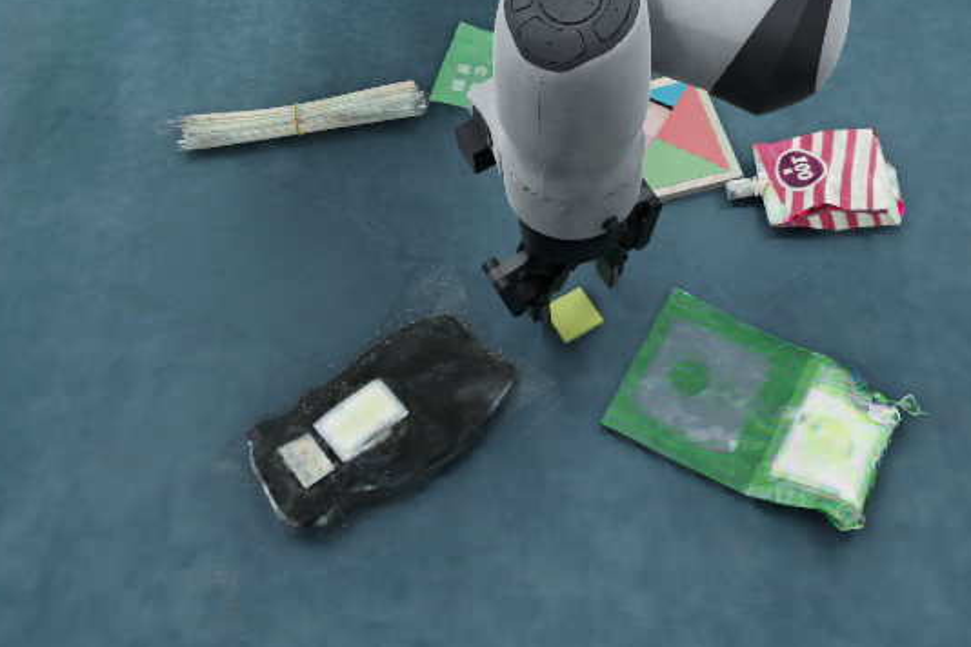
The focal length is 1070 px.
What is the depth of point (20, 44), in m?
1.011
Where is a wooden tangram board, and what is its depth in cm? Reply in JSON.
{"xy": [708, 182], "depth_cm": 90.6}
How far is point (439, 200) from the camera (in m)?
0.916
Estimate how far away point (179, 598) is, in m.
0.769
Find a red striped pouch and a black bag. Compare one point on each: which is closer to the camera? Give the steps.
Red striped pouch: at (795, 169), depth ≈ 88.8 cm
Black bag: at (364, 426), depth ≈ 79.2 cm
Compare the depths: 79.2 < 88.8
Closer to the camera: black bag
